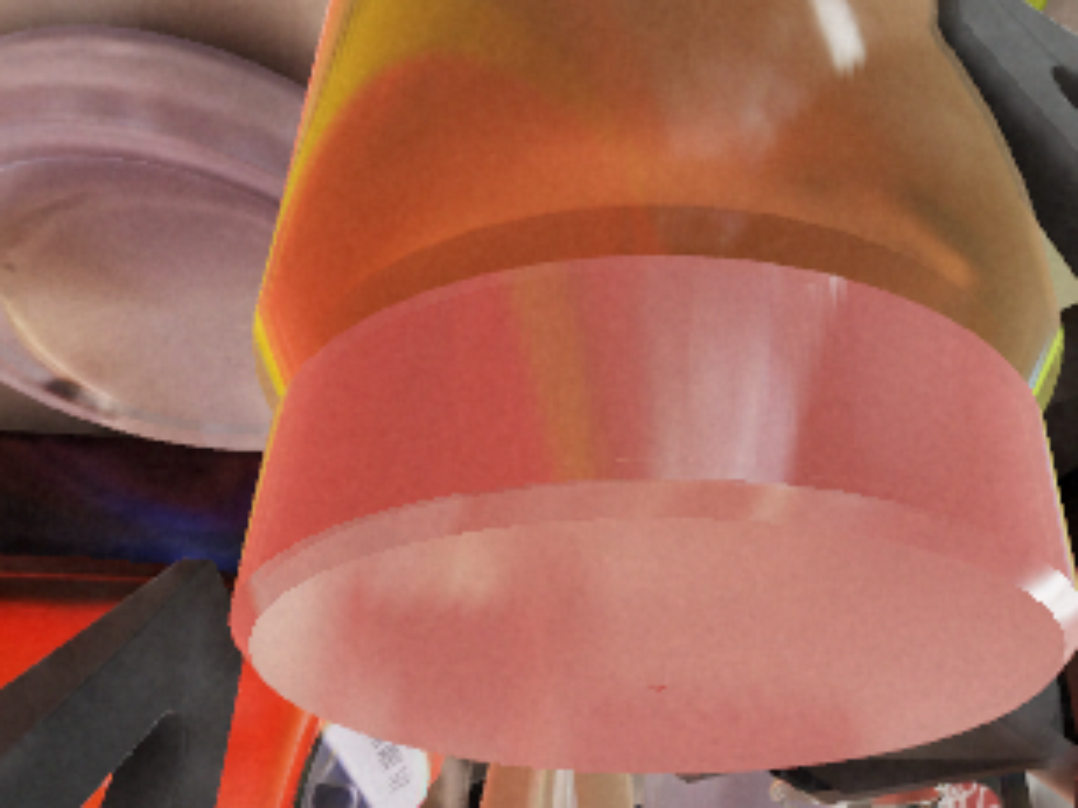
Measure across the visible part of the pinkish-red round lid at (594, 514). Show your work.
Real span ≈ 6.5 cm
Edges: (252, 514), (1064, 514)
Span in the image = 1064 − 252 = 812 px
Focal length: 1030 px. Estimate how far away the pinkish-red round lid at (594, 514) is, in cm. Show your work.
Depth = focal length × real span / span in the image = 1030 × 6.5 / 812 = 8.2 cm
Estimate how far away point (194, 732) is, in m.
0.10
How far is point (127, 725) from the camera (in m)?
0.09
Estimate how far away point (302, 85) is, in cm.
22.2
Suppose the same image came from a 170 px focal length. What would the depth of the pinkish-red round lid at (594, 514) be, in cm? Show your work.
Depth = focal length × real span / span in the image = 170 × 6.5 / 812 = 1.4 cm
